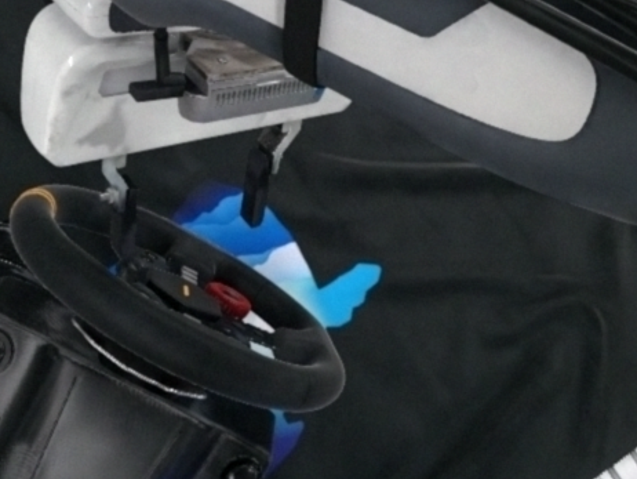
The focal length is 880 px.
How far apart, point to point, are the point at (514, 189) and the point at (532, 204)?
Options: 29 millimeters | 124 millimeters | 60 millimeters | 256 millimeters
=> 29 millimeters
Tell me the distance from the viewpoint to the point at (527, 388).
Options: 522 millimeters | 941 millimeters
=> 941 millimeters
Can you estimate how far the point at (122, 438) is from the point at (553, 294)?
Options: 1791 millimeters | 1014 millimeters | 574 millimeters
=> 574 millimeters
